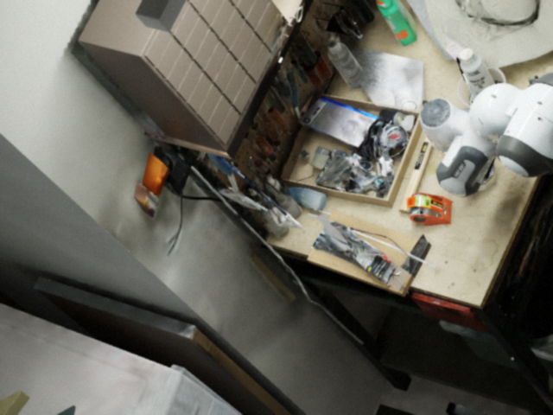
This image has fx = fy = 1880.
depth at the white leaflet at [407, 77] - 4.5 m
closer one (point [282, 382], point [205, 6]) - point [205, 6]
viewer distance to the red tool case at [438, 307] - 4.3 m
point [195, 115] observed depth - 3.9 m
3D distance between the white leaflet at [407, 77] and the red tool case at [438, 307] - 0.6 m
